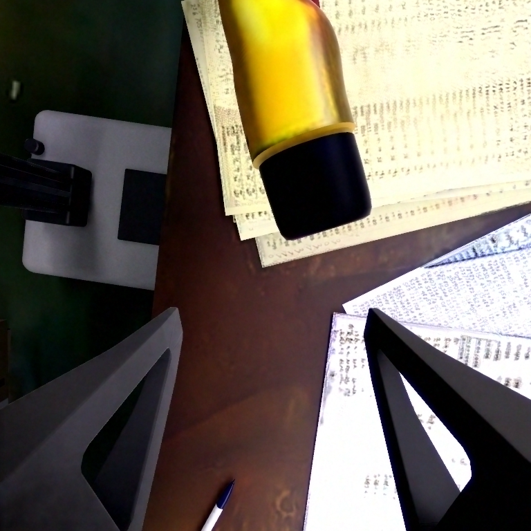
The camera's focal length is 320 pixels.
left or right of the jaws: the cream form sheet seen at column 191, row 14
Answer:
Left, judging by the image.
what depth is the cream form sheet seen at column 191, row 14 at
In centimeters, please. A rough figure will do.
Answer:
Around 26 cm.
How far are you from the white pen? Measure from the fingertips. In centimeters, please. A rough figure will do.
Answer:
25 cm from the fingertips.
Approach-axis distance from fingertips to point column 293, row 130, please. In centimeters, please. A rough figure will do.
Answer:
Looks like 4 cm.
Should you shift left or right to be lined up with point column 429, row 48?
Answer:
That's right.
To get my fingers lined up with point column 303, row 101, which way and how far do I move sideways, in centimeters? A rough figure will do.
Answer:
Best guess: 1 cm right.
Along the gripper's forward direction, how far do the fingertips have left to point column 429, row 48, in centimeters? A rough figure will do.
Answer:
22 cm.
